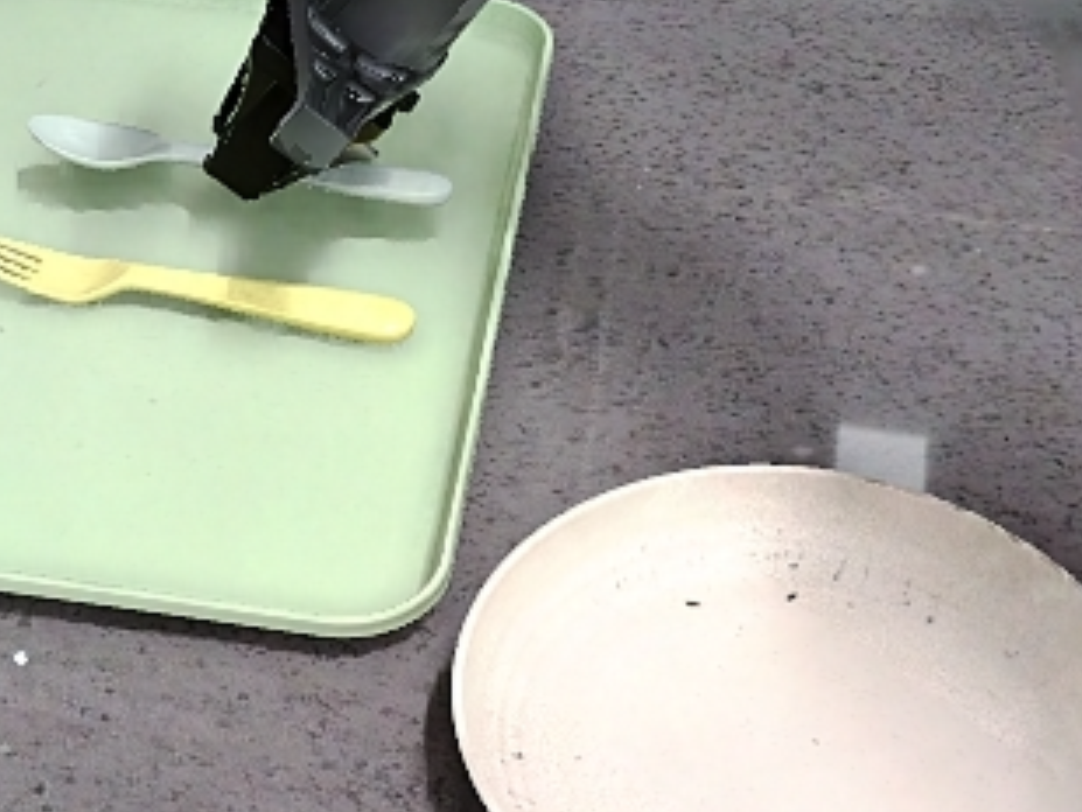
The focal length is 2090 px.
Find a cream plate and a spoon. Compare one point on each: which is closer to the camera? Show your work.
Cream plate: at (880, 778), depth ≈ 58.4 cm
Spoon: at (117, 148), depth ≈ 77.4 cm
Comparison: 58.4 < 77.4
Closer to the camera: cream plate
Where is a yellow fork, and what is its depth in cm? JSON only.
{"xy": [47, 264], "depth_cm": 74.7}
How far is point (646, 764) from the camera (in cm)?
58.6
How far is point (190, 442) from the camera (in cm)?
68.8
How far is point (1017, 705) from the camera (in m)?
0.604
